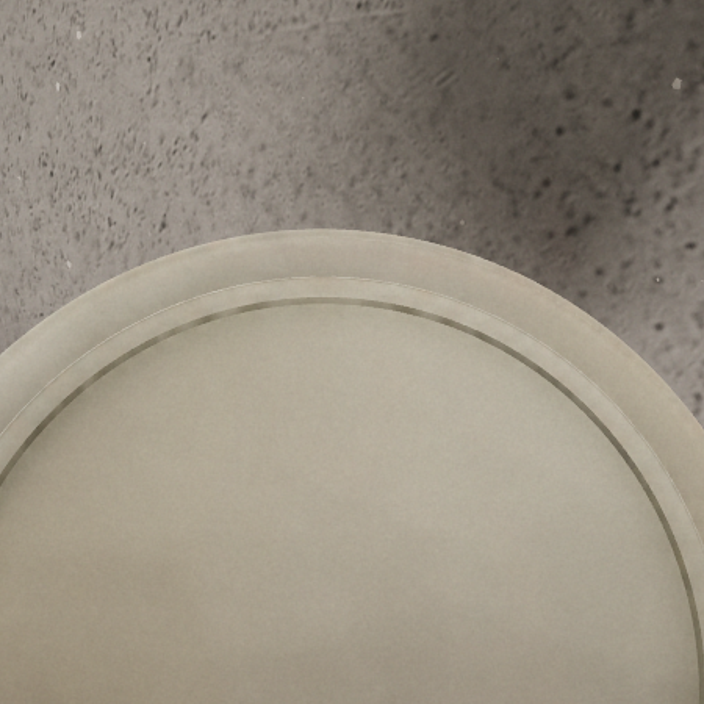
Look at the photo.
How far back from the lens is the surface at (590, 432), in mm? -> Approximately 100 mm
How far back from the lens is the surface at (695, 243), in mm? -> Approximately 261 mm
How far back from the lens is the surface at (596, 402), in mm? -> Approximately 99 mm
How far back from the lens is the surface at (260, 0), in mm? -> Approximately 340 mm
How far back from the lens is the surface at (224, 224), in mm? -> Approximately 372 mm
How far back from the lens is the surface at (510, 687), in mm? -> Approximately 92 mm
